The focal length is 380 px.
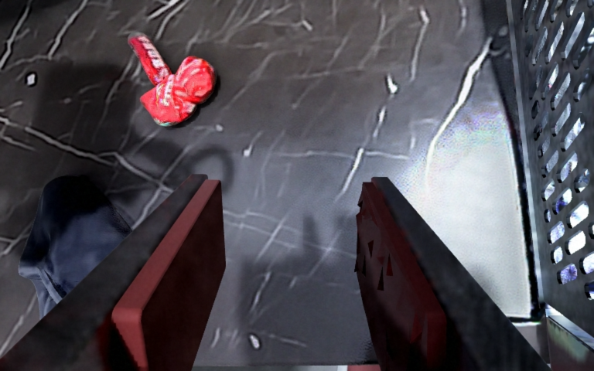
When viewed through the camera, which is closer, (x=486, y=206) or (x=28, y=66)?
(x=486, y=206)

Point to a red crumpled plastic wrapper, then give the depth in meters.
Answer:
(176, 107), 0.298 meters

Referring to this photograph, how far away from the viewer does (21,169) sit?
1.196 ft

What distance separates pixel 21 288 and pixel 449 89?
411 millimetres

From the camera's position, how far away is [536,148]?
228mm

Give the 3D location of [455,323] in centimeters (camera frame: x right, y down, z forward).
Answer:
(1.5, 1.4, 3.7)

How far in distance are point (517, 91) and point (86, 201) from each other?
0.339 metres

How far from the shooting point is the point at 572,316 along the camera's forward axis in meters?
0.196

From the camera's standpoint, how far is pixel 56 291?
271 mm

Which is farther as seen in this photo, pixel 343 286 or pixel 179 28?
pixel 179 28

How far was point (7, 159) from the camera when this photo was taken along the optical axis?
370 mm

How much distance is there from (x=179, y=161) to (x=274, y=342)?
0.541ft

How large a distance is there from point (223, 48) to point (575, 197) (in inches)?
10.36

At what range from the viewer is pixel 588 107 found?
0.533 ft

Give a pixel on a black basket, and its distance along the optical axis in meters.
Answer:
(576, 298), 0.190 meters

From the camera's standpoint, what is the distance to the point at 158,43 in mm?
330

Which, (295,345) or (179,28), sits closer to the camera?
(295,345)

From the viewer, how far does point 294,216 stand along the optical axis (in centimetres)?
28.7

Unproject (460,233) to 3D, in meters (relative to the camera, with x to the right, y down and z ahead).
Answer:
(0.110, 0.033, 0.254)
